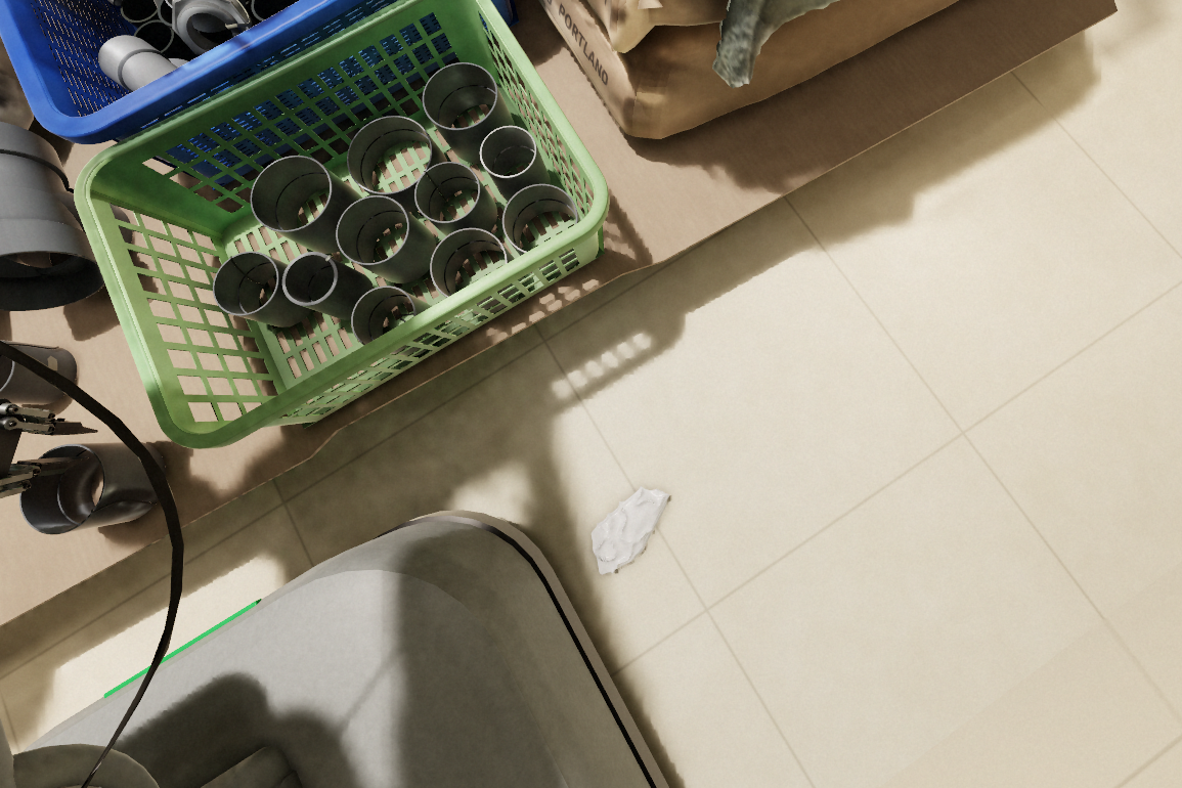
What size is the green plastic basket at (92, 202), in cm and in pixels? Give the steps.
Physical size: about 45.8 cm
Opposite edges: (122, 330), (560, 107)
Size in the image = sqrt((560 - 122)^2 + (330 - 107)^2) = 492 px
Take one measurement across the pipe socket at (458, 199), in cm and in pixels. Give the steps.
Physical size: about 7.1 cm
Opposite edges: (429, 220), (481, 183)
Size in the image = sqrt((481 - 429)^2 + (220 - 183)^2) = 64 px
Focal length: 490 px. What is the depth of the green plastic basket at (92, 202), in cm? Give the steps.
Distance = focal length * physical size / size in the image = 490 * 45.8 / 492 = 45.6 cm
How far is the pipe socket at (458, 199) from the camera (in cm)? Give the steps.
Distance = focal length * physical size / size in the image = 490 * 7.1 / 64 = 54.4 cm
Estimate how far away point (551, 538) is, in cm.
68.3
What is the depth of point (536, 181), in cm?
57.6
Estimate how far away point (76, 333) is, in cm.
60.7
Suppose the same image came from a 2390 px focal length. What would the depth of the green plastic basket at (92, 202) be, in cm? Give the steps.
Distance = focal length * physical size / size in the image = 2390 * 45.8 / 492 = 222.5 cm
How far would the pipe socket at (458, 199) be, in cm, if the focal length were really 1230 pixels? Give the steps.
Distance = focal length * physical size / size in the image = 1230 * 7.1 / 64 = 136.5 cm
